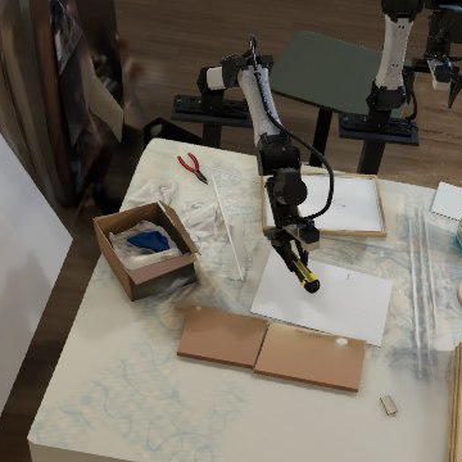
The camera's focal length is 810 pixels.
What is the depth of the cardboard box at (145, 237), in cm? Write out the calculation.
True span: about 20.2 cm
Endpoints: (136, 206), (162, 292)
Apparent span = sqrt((162 - 136)^2 + (292 - 206)^2) = 90 px
Distance = focal length * true span / apparent span = 810 * 20.2 / 90 = 181.8 cm
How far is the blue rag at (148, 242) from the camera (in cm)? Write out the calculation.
True span: about 7.8 cm
Endpoints: (132, 244), (168, 240)
Apparent span = sqrt((168 - 132)^2 + (244 - 240)^2) = 36 px
Distance = focal length * true span / apparent span = 810 * 7.8 / 36 = 175.5 cm
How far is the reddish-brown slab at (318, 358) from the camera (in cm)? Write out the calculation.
True span: about 21.3 cm
Endpoints: (262, 347), (362, 367)
Apparent span = sqrt((362 - 262)^2 + (367 - 347)^2) = 102 px
Distance = focal length * true span / apparent span = 810 * 21.3 / 102 = 169.1 cm
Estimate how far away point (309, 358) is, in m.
1.689
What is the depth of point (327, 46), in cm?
277.7
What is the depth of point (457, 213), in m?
2.078
